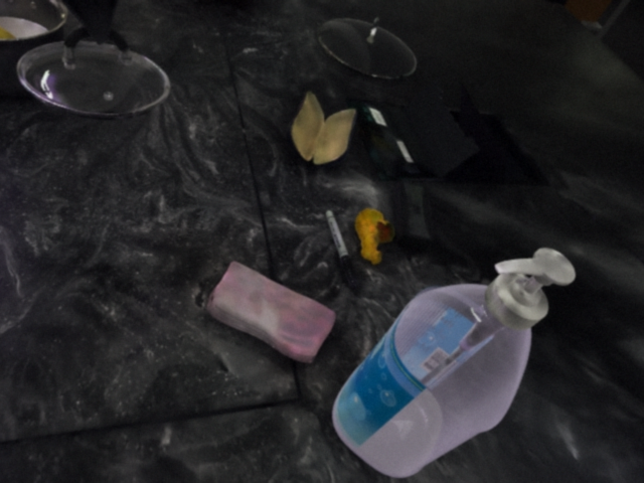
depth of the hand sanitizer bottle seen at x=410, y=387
36.7 cm

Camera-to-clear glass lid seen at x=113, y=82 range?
54.2 cm

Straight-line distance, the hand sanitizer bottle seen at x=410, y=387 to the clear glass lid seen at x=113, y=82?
46.9 cm

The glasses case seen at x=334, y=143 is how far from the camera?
79.2 cm

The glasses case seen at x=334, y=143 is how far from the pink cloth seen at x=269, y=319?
37.2 cm

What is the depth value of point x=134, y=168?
65.1 cm

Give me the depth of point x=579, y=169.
99.9 cm

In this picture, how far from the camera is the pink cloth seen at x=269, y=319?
53.4 cm

